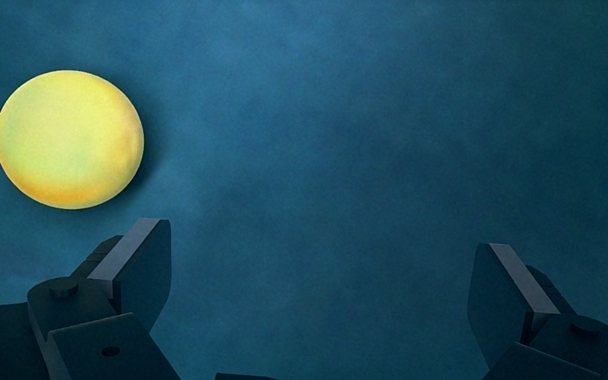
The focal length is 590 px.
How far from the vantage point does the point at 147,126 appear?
246 mm

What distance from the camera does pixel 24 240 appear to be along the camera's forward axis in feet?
0.79

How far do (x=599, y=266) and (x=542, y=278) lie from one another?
0.13 metres

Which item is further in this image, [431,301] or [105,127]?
[431,301]

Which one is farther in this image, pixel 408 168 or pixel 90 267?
pixel 408 168

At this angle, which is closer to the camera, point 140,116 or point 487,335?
point 487,335

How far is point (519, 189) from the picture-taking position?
9.72 inches

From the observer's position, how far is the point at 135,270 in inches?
4.84

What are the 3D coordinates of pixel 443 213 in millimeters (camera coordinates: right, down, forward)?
(58, 10, 246)

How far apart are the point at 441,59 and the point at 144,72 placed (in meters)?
0.12

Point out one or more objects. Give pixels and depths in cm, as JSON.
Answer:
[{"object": "yellow ball", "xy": [92, 130], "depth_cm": 20.0}]

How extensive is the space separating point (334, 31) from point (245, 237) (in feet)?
0.31

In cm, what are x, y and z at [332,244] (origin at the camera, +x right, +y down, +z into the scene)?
(1.2, 2.2, 24.4)

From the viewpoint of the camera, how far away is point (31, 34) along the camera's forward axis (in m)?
0.25

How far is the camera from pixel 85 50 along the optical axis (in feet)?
0.81

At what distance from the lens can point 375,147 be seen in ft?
0.81

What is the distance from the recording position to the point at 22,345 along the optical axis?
102 millimetres

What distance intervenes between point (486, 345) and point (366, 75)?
143 mm
